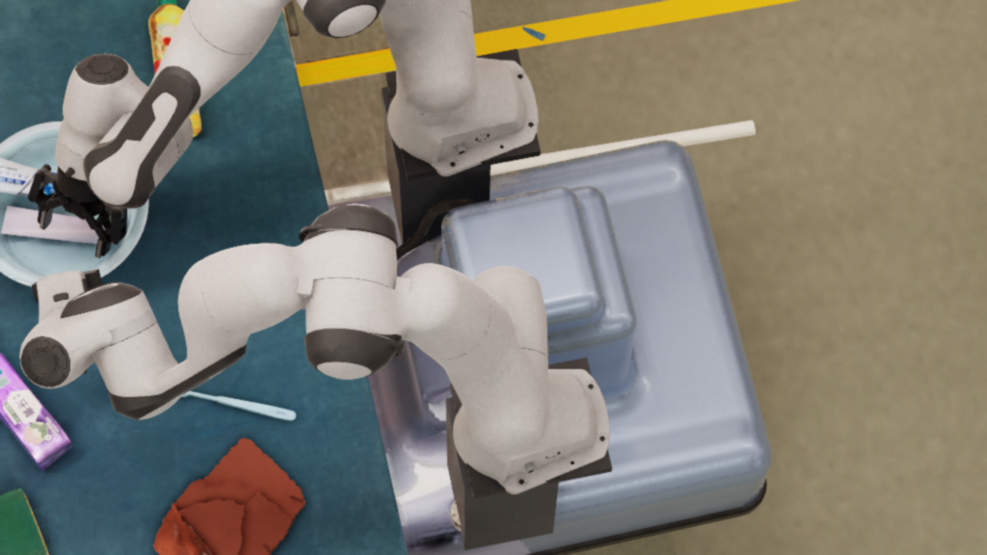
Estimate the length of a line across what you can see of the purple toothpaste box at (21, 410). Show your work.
Real size ≈ 5.9 cm
Opposite edges: (5, 424), (37, 399)
Size in pixels = √((37 − 5)² + (424 − 399)²) = 41 px
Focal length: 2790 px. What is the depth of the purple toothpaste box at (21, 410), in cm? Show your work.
Distance from the camera = focal length × real size ÷ size in pixels = 2790 × 5.9 ÷ 41 = 401.5 cm
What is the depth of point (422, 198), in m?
4.29
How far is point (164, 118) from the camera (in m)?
3.63
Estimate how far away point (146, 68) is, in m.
4.22
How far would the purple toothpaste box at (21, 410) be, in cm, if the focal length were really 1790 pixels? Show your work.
Distance from the camera = focal length × real size ÷ size in pixels = 1790 × 5.9 ÷ 41 = 257.6 cm
